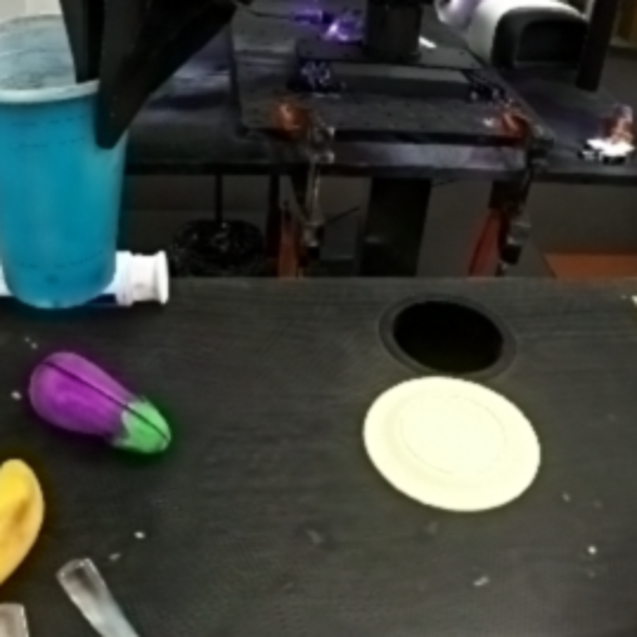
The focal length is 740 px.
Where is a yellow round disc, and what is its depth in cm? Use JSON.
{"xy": [453, 434], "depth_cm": 38.1}
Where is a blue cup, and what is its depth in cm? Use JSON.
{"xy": [24, 93], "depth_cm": 25.4}
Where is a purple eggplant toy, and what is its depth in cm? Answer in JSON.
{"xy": [143, 429], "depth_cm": 33.9}
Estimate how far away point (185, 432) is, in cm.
37.0
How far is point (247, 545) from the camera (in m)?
0.317
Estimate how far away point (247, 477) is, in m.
0.351
